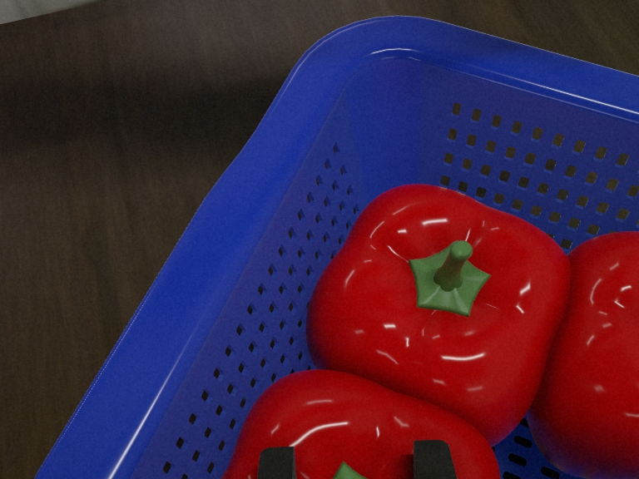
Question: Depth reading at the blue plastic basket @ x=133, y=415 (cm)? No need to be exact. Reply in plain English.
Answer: Roughly 18 centimeters.

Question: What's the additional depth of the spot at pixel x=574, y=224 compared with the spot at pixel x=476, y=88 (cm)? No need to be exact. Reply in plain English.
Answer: The spot at pixel x=574, y=224 is farther by 9 centimeters.

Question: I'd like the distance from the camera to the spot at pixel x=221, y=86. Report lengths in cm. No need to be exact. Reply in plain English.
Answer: I'd estimate 38 centimeters.

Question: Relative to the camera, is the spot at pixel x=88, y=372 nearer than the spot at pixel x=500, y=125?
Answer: no

